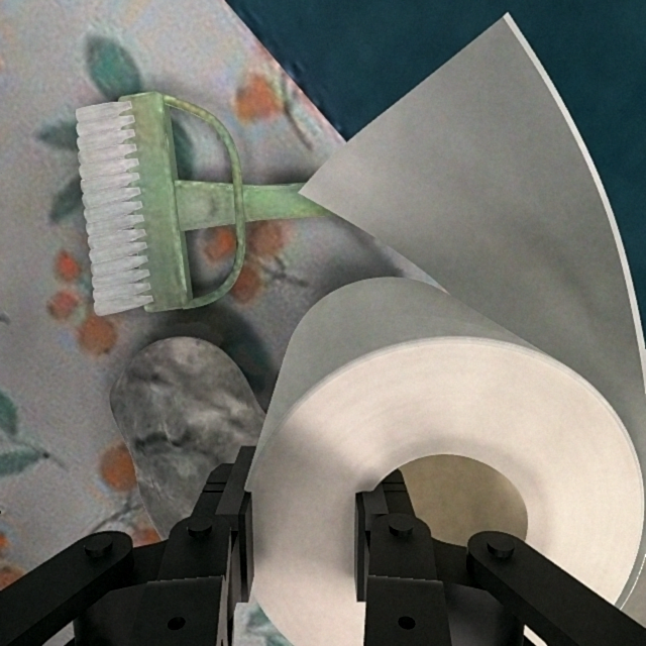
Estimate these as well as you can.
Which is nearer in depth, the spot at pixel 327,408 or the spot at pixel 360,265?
the spot at pixel 327,408
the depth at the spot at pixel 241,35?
251 millimeters
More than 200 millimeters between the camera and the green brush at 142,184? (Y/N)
Y
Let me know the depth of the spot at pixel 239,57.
253 millimeters
